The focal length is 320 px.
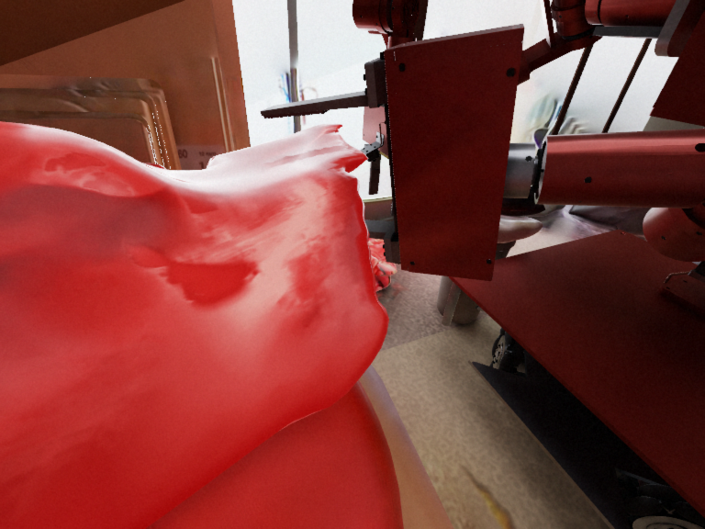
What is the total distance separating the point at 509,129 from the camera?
0.615 feet

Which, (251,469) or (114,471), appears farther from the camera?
(251,469)

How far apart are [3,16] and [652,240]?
0.888 metres

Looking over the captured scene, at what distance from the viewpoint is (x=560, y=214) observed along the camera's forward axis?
151.2cm

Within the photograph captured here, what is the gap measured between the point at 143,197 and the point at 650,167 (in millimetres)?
282

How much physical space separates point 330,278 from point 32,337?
11.3cm

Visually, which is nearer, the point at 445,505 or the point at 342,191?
the point at 342,191

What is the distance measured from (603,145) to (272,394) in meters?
0.218

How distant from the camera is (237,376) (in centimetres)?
12.3

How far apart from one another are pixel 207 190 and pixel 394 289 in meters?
0.826

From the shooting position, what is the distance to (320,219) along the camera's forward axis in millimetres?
165

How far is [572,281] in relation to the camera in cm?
65.2

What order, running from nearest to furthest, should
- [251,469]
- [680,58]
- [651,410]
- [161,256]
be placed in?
1. [251,469]
2. [161,256]
3. [680,58]
4. [651,410]

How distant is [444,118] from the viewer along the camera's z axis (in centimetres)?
19.7

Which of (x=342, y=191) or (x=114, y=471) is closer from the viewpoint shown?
(x=114, y=471)

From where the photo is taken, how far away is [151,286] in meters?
0.153

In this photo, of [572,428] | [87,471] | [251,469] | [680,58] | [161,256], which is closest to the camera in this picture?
[87,471]

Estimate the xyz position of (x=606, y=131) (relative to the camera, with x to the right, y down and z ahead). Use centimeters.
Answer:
(123.9, -64.7, 157.1)

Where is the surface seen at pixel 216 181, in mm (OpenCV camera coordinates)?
(-112, -68, 265)

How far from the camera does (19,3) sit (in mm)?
500

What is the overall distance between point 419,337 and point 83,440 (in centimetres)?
79.9

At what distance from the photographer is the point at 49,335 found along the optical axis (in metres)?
0.122

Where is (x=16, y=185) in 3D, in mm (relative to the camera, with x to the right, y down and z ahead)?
(-156, -37, 150)
